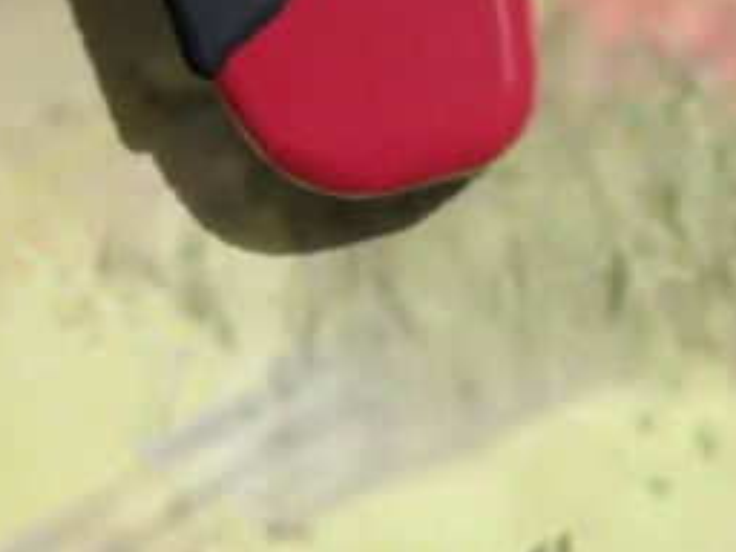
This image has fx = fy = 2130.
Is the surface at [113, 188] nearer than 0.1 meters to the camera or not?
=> nope
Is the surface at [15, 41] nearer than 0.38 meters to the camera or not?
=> yep
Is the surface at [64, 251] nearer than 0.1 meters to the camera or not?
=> nope
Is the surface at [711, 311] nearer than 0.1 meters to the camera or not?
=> nope
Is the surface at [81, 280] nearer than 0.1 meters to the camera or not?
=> nope
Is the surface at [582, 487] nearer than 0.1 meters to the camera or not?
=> nope
